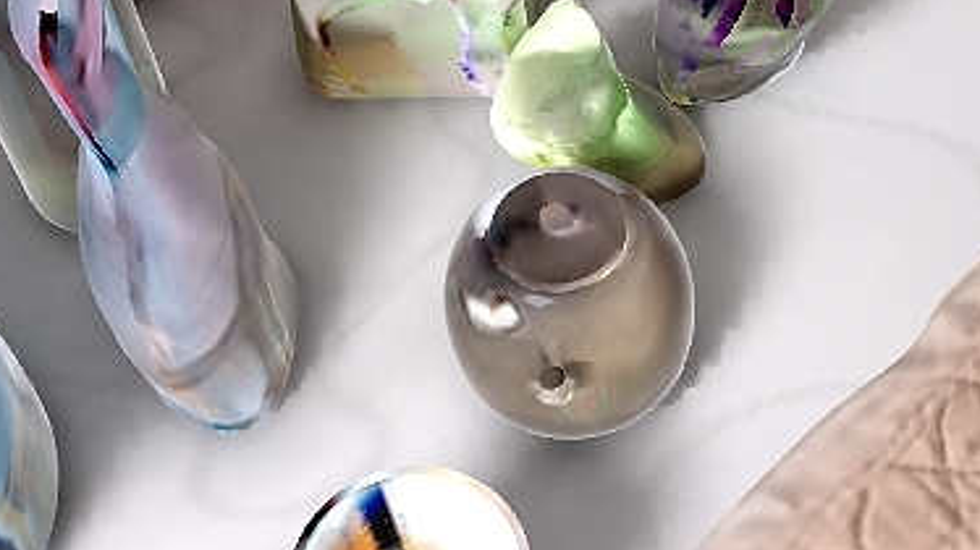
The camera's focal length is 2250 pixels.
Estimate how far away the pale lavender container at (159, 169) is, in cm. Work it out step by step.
Actual size ≈ 4.9 cm
Endpoints: (79, 214), (211, 141)
Size in the image = sqrt((211 - 79)^2 + (214 - 141)^2) = 151 px
Distance from the camera = focal length * actual size / size in the image = 2250 * 4.9 / 151 = 73.0 cm
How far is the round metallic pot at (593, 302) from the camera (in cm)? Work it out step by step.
Actual size ≈ 8.5 cm
Endpoints: (442, 302), (693, 302)
Size in the image = 693 - 442 = 251 px
Distance from the camera = focal length * actual size / size in the image = 2250 * 8.5 / 251 = 76.2 cm
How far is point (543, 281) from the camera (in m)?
0.726
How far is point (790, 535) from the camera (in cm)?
72.8
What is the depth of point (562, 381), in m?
0.719
